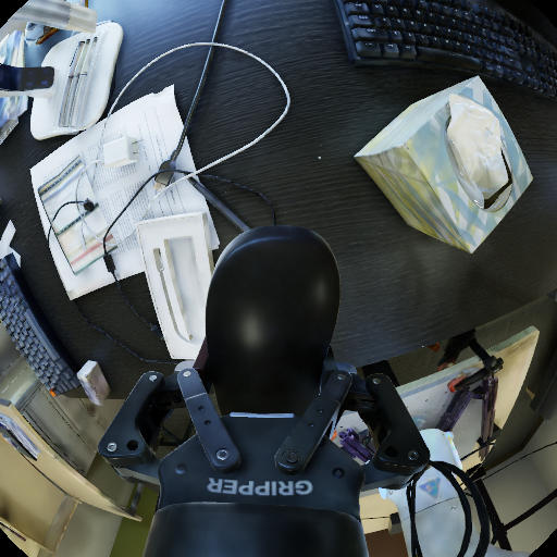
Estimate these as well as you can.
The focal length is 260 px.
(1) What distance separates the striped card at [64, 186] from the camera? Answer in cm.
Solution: Approx. 26.6 cm.
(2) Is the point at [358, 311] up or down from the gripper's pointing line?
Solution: Down.
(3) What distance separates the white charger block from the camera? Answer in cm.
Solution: Approx. 23.4 cm.
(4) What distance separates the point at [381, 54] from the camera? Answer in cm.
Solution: Approx. 19.9 cm.
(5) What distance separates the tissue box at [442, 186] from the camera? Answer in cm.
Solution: Approx. 15.6 cm.
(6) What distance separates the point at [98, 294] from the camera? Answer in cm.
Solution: Approx. 33.8 cm.
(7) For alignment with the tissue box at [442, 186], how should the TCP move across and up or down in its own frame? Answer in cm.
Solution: Right: 12.9 cm, up: 11.4 cm.
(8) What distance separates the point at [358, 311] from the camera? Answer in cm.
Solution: Approx. 34.1 cm.
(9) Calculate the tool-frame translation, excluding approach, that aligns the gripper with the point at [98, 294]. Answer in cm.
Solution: Left: 27.6 cm, down: 4.0 cm.
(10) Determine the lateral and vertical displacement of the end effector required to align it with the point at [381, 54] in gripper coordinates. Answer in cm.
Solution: Right: 12.5 cm, up: 27.2 cm.
